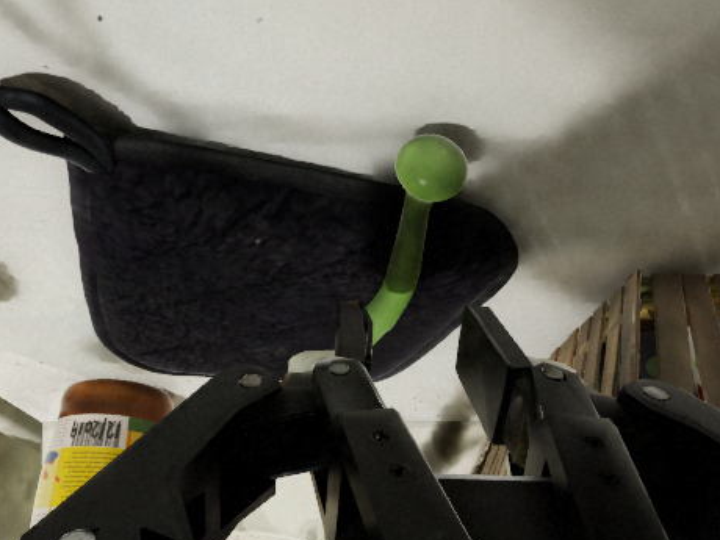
In camera coordinates, the spot at (130, 507) has a depth of 8 cm.
Comparing the green utensil at pixel (424, 180) with the spot at (496, 486), the object at greater depth is the green utensil at pixel (424, 180).
Looking at the spot at (450, 429) and the spot at (719, 399), the one further back is the spot at (450, 429).
The distance from the green utensil at pixel (424, 180) to the spot at (130, 507) is 11 cm.
The camera's distance to the spot at (86, 501) comes out to 8 cm.
